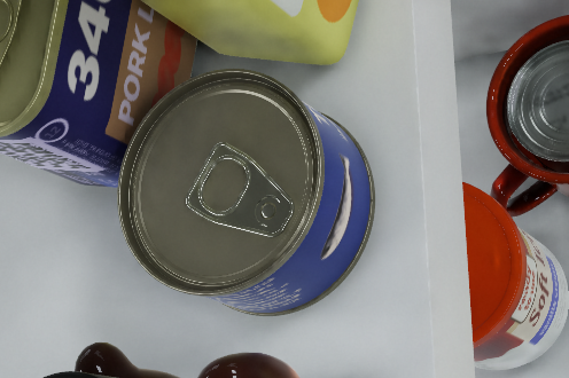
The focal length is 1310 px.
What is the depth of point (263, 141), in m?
0.378
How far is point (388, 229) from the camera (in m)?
0.394
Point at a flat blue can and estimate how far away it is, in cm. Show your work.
Position in the image: (224, 219)
Edge pixels: (126, 151), (370, 232)
Size in the image = √((370 - 126)² + (232 - 151)²) = 257 px
Actual size ≈ 7.8 cm
Distance from the camera = focal length × actual size / size in the image = 1310 × 7.8 / 257 = 39.8 cm
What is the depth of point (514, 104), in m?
0.698
